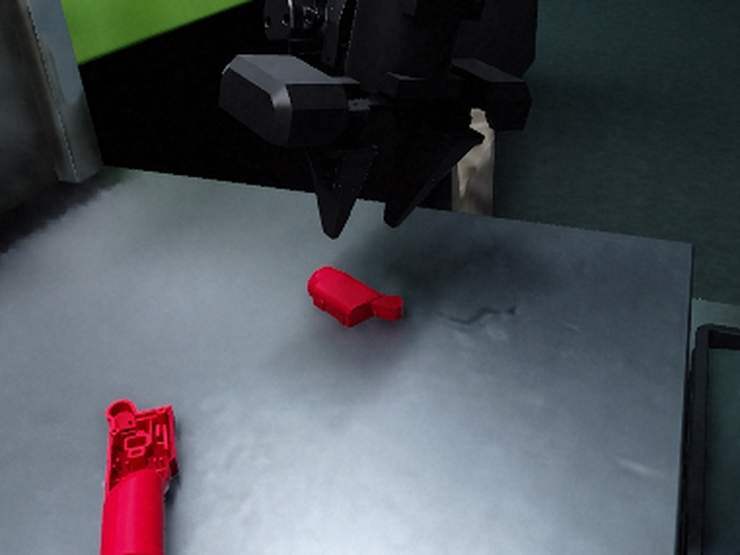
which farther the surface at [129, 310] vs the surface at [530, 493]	the surface at [129, 310]
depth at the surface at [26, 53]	62 centimeters
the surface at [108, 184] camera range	68 centimeters
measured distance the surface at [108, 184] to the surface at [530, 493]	51 centimeters
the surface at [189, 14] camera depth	92 centimeters
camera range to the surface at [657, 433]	36 centimeters
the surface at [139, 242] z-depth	57 centimeters
